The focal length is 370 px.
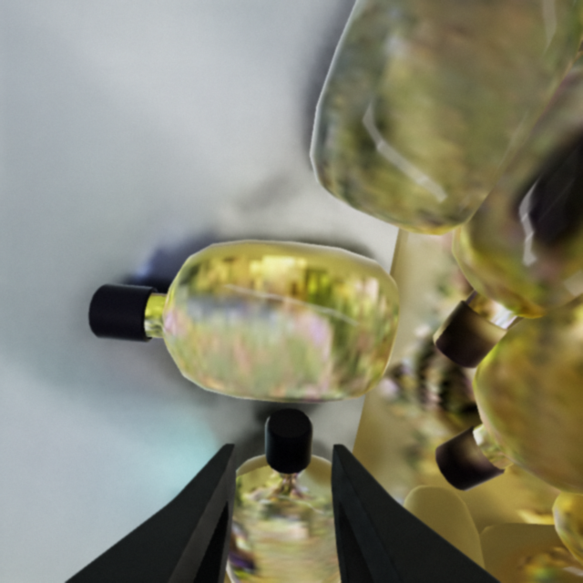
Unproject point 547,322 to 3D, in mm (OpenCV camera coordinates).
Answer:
(60, 7, 87)

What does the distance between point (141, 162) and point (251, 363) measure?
2.36 inches

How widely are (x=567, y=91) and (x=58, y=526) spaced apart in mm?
213

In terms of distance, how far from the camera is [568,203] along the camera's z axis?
0.07m

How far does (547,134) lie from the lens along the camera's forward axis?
2.86 inches

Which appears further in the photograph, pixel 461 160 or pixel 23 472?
pixel 23 472

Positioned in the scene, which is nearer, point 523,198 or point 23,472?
point 523,198

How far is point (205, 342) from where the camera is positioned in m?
0.09

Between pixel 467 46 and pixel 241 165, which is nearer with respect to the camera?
pixel 467 46

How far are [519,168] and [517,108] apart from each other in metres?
0.01

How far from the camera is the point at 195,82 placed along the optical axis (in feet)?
0.30

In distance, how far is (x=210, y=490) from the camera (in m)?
0.08

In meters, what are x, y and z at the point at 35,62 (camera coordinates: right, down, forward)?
(-0.061, -0.055, 0.088)

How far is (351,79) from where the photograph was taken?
7.3 cm

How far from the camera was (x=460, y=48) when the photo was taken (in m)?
0.07

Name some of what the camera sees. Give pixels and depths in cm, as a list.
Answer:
- perfume bottle (250, 314): 8.8 cm

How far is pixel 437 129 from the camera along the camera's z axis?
73mm

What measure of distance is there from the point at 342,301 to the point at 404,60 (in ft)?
0.16
